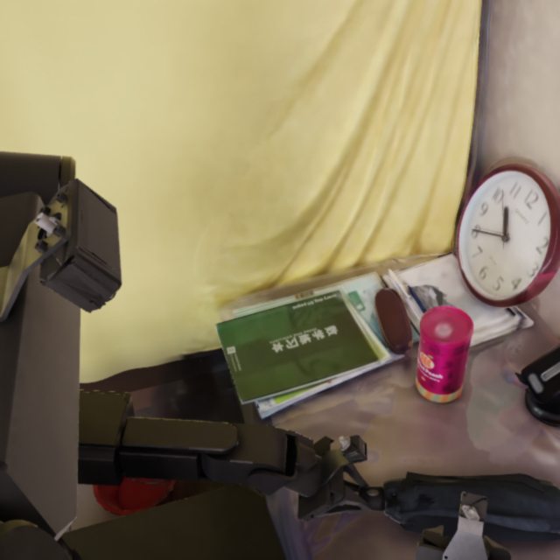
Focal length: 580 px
Roughly how far is the large green book at column 309, row 351 from point column 430, row 490 in the actual scene?
a: 33.8 cm
b: 20.3 cm
a: 33.8 cm
Say the depth of the magenta snack can at column 444, row 361.
a: 56.4 cm
b: 91.4 cm
c: 147.9 cm
b: 91.4 cm
Compared with point column 476, row 507, is the brown glasses case at column 393, row 315 farther from the camera?
a: Yes
b: No
a: Yes
which is deeper the round wall clock at column 500, row 255 or point column 430, row 490
a: point column 430, row 490
b: the round wall clock at column 500, row 255
b: the round wall clock at column 500, row 255
depth of point column 172, row 469
a: 37.3 cm
b: 155.0 cm
c: 315.9 cm
d: 76.0 cm
d: 76.0 cm
